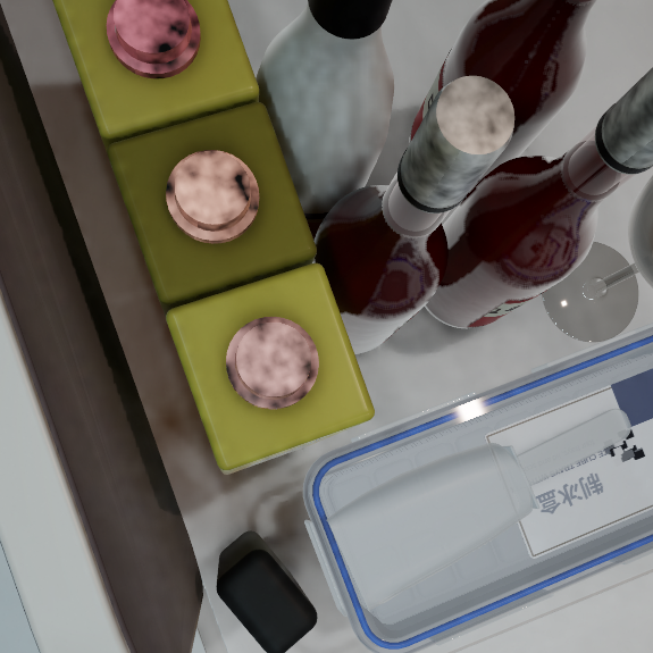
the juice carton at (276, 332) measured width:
6.9 centimetres
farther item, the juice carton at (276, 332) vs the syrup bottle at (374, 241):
the syrup bottle
